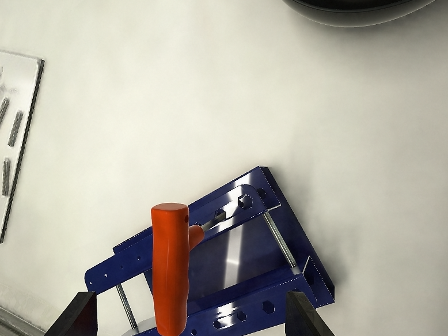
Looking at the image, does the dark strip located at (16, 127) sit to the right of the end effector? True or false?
false
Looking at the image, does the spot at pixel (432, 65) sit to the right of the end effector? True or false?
true
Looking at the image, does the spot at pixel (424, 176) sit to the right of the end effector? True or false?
true
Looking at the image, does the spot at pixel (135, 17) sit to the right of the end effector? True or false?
false
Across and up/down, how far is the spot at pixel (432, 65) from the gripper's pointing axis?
18.9 cm right, 13.2 cm up
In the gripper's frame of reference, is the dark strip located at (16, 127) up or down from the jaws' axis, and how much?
9.0 cm up
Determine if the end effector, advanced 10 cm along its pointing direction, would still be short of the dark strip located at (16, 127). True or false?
true
